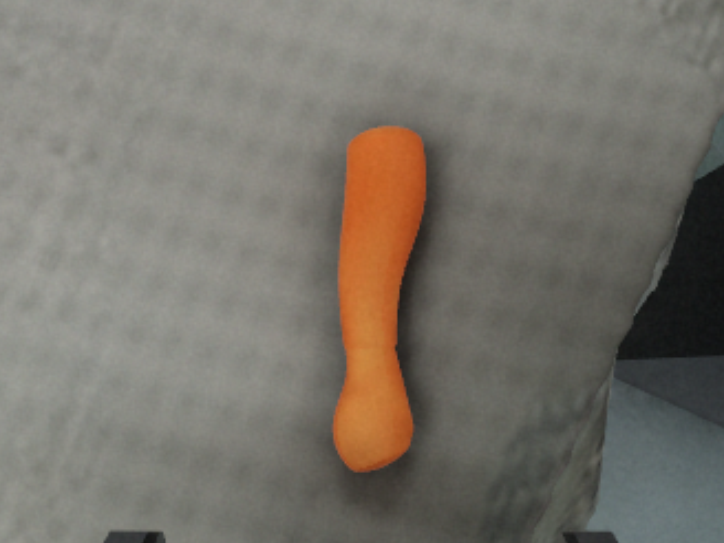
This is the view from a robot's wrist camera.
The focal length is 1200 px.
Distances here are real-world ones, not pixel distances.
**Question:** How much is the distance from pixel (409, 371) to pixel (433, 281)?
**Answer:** about 2.0 cm

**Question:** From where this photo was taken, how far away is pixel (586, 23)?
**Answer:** about 26.1 cm

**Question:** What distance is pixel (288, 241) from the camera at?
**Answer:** about 25.8 cm

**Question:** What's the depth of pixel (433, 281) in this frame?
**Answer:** about 25.7 cm

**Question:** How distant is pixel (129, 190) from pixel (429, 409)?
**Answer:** about 8.0 cm

